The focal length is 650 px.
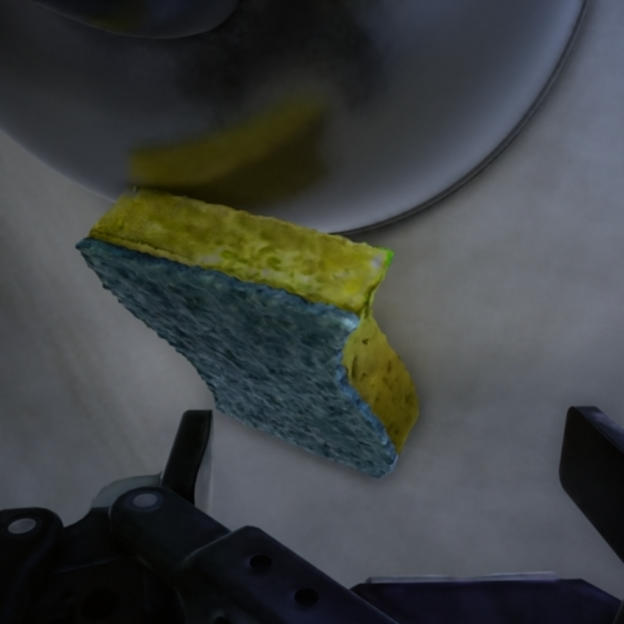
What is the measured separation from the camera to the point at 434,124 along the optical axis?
0.500 ft

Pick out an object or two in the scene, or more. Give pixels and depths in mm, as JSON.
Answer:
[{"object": "sponge", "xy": [216, 289], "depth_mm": 136}]

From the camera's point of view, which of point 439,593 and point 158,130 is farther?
point 158,130

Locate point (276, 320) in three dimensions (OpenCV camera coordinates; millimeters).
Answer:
(-8, 2, 139)

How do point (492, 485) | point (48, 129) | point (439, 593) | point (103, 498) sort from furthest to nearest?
1. point (492, 485)
2. point (48, 129)
3. point (103, 498)
4. point (439, 593)

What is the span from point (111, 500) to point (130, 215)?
67mm

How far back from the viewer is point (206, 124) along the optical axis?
13.4cm

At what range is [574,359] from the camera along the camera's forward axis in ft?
0.69

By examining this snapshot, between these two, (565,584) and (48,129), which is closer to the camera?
(565,584)

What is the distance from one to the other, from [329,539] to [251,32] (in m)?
0.19

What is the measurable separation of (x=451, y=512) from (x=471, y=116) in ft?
0.45

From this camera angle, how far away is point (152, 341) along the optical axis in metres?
0.27

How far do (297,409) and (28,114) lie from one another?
0.345ft

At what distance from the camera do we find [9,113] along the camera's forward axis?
15.0 centimetres

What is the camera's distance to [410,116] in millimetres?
145

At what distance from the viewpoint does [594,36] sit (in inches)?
8.00

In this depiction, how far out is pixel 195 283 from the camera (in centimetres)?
13.9

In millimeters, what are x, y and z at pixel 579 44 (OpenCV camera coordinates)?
(85, -85, 205)
